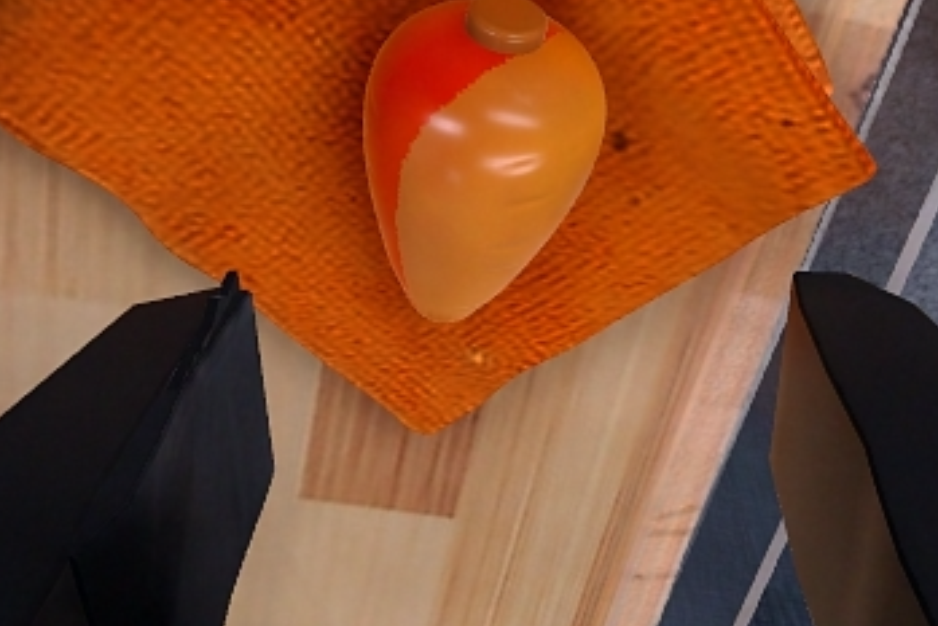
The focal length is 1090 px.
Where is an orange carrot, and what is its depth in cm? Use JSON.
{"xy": [498, 87], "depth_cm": 13.4}
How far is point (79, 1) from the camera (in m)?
0.154
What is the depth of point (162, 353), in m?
0.092
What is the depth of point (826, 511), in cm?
9.1
